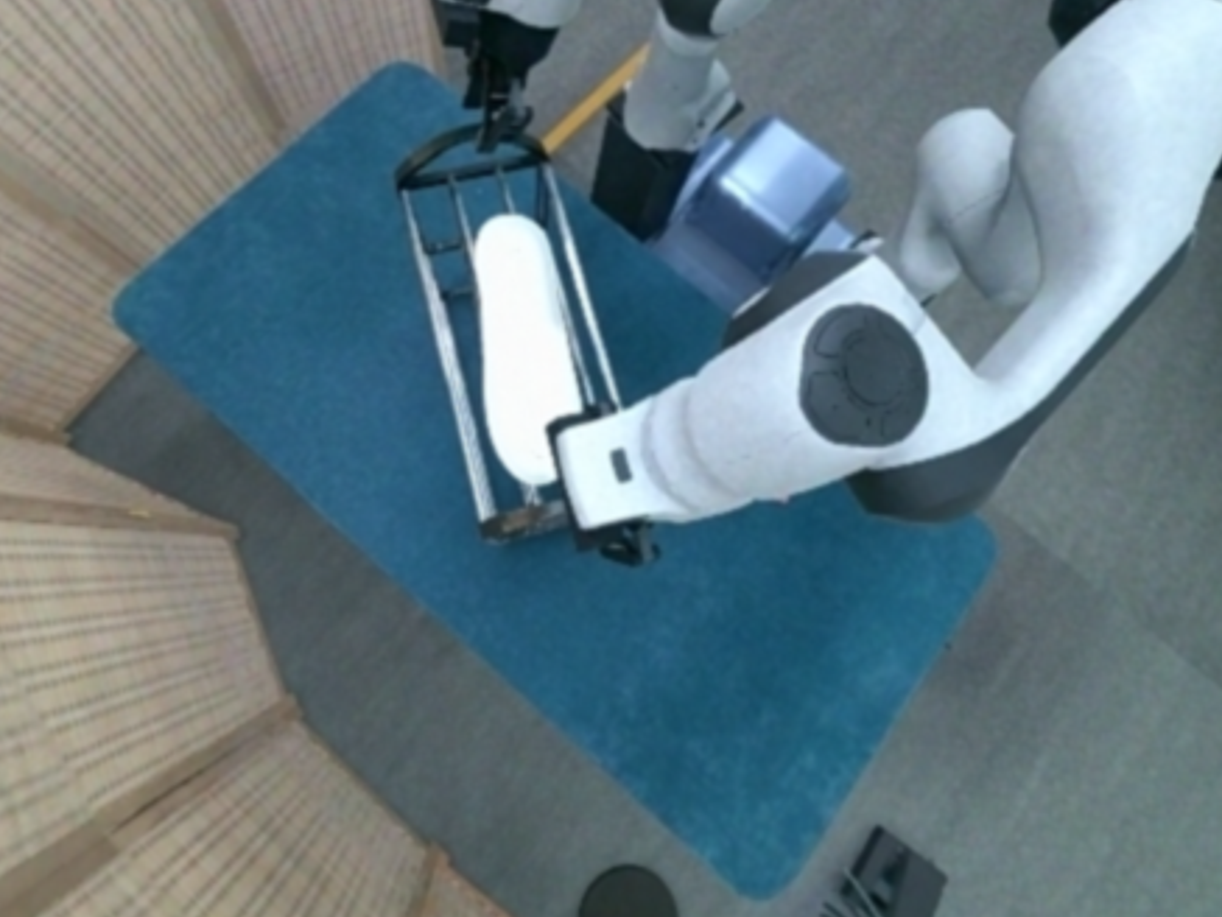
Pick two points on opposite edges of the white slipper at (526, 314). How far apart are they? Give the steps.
True size ≈ 27.6 cm
Edge pixels: (521, 215), (537, 483)
Apparent size = √((537 − 521)² + (483 − 215)²) = 268 px
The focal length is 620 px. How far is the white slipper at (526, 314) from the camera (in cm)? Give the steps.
Distance from the camera = focal length × true size / apparent size = 620 × 27.6 / 268 = 63.9 cm
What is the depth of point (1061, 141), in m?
0.38
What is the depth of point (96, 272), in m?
1.45
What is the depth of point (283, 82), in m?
1.55
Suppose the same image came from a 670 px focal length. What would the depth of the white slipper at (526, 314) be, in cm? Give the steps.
Distance from the camera = focal length × true size / apparent size = 670 × 27.6 / 268 = 69.0 cm
